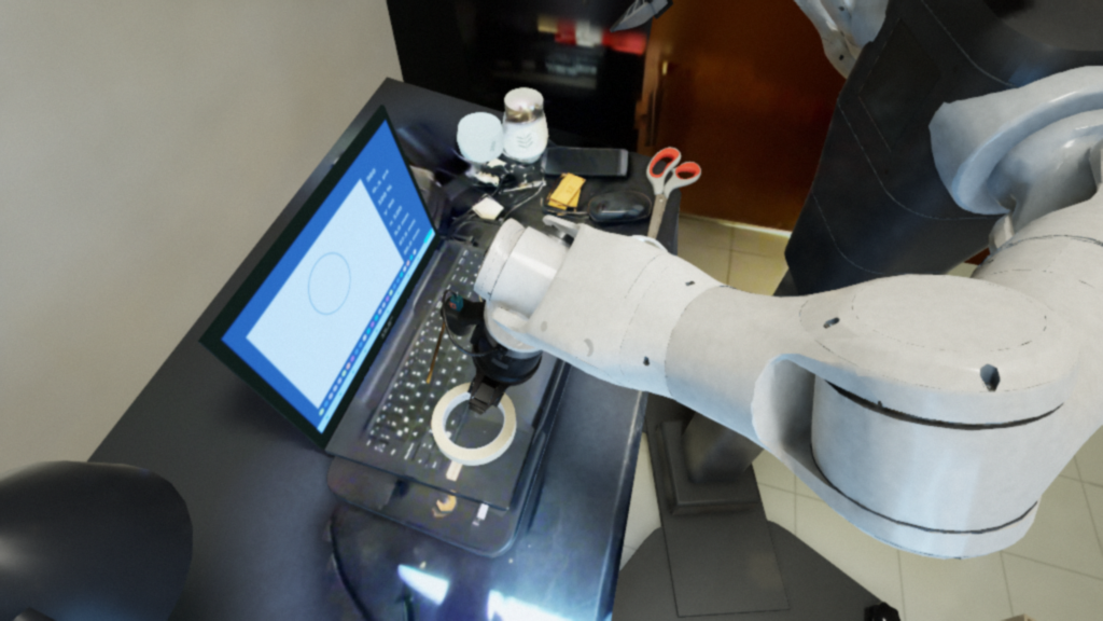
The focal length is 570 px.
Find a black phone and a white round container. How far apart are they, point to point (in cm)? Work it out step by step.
Black phone: at (611, 161), depth ≈ 103.6 cm
White round container: at (486, 137), depth ≈ 99.2 cm
Offset across the image ≈ 22.4 cm
Depth offset = 103.6 - 99.2 = 4.4 cm
Straight-line distance = √(offset across the image² + depth offset²) = √(22.4² + 4.4²) = 22.8 cm
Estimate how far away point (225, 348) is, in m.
0.541
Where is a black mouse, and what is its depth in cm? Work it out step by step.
Location: (625, 205)
Opposite edges: (588, 205), (651, 205)
Size in pixels = 651 - 588 = 63 px
True size ≈ 10.7 cm
Depth = focal length · true size / size in pixels = 570 · 10.7 / 63 = 96.8 cm
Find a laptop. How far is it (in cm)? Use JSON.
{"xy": [368, 259], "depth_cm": 73.1}
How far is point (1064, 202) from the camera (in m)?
0.404
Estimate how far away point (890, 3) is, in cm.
54.2
